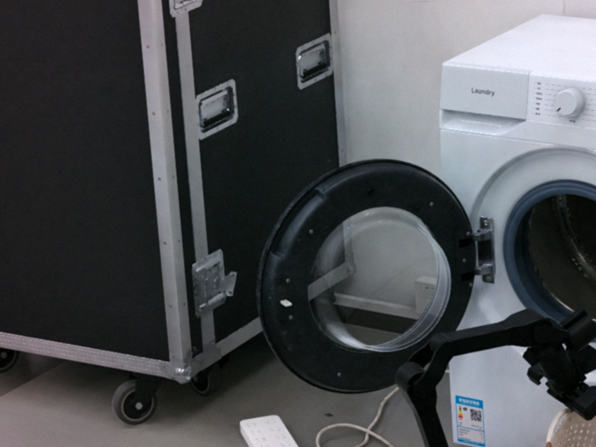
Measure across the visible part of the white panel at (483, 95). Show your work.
True span ≈ 9.7 cm
Edge pixels: (481, 114), (487, 65)
Span in pixels = √((487 - 481)² + (114 - 65)²) = 49 px
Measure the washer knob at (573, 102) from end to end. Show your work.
True span ≈ 5.8 cm
Edge pixels: (555, 102), (585, 102)
Span in pixels = 585 - 555 = 30 px
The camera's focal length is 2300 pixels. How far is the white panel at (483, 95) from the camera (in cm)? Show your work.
Distance from the camera = focal length × true span / span in pixels = 2300 × 9.7 / 49 = 455.3 cm
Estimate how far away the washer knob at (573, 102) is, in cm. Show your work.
Distance from the camera = focal length × true span / span in pixels = 2300 × 5.8 / 30 = 444.7 cm
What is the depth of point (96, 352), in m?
5.08
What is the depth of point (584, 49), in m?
4.63
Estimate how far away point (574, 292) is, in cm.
494.1
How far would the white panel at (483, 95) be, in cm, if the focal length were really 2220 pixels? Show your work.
Distance from the camera = focal length × true span / span in pixels = 2220 × 9.7 / 49 = 439.5 cm
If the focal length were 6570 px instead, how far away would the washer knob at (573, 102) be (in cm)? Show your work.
Distance from the camera = focal length × true span / span in pixels = 6570 × 5.8 / 30 = 1270.2 cm
